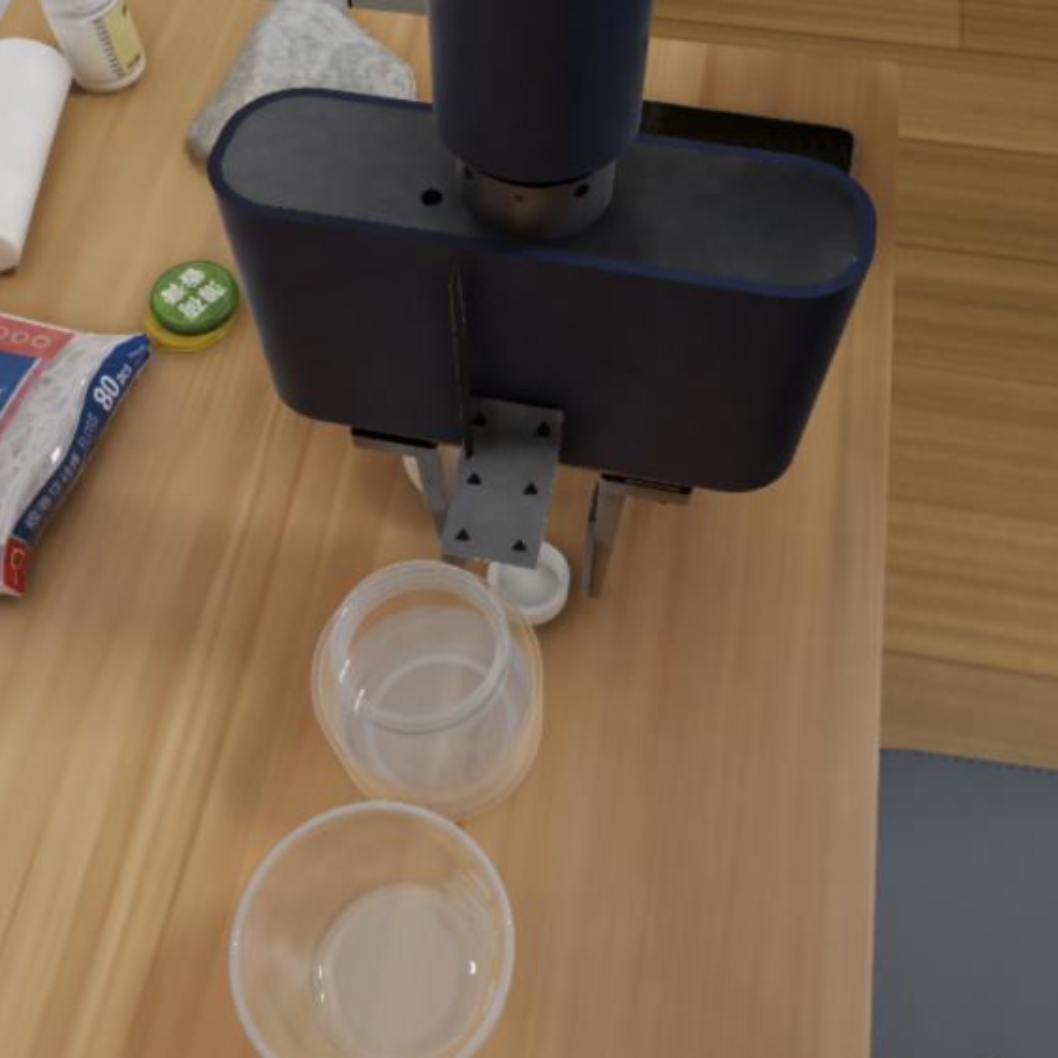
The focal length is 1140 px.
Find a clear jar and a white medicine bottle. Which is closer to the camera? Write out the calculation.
Clear jar: at (463, 716), depth ≈ 34.2 cm
White medicine bottle: at (102, 31), depth ≈ 55.9 cm
Compare the depths: 34.2 < 55.9
Closer: clear jar
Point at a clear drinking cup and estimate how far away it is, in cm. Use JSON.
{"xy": [320, 976], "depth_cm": 37.4}
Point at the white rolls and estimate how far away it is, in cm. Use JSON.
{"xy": [14, 128], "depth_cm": 53.6}
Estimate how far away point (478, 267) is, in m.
0.268
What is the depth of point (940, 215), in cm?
150.4
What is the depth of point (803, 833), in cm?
40.3
